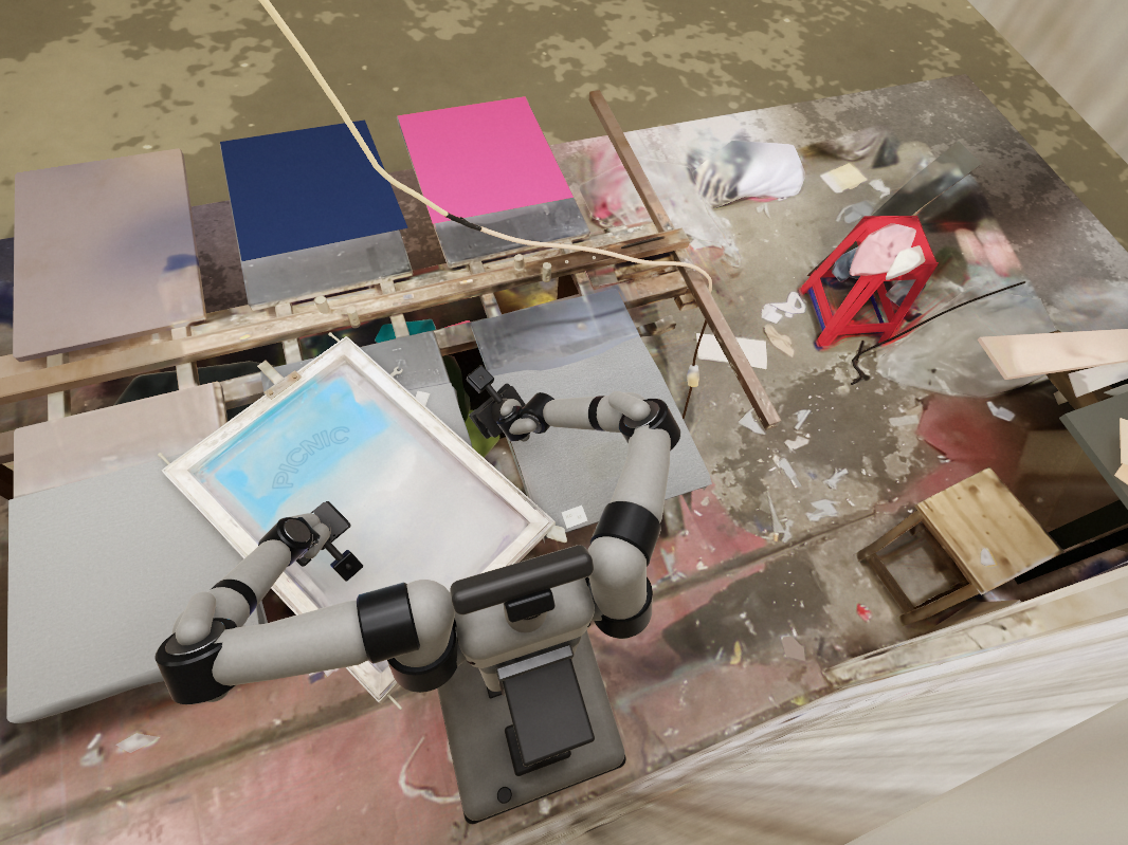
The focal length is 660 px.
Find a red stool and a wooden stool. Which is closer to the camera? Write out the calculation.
Red stool: at (886, 235), depth ≈ 256.8 cm
Wooden stool: at (1014, 551), depth ≈ 198.5 cm
Depths: 198.5 < 256.8
Closer to the camera: wooden stool
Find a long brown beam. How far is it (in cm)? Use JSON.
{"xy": [94, 368], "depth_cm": 150.7}
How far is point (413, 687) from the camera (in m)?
0.905
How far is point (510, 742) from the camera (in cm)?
180.5
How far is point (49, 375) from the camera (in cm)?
148.8
